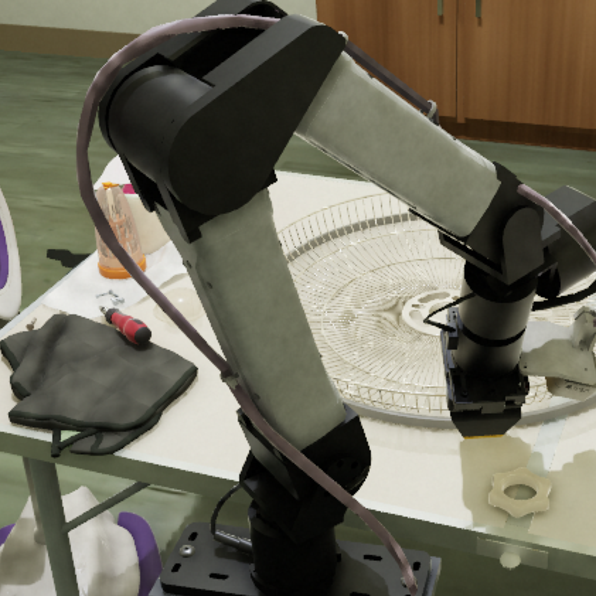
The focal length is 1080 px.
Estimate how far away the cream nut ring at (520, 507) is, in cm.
92.3
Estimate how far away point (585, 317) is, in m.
0.90
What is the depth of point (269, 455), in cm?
74.0
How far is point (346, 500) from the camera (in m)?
0.71
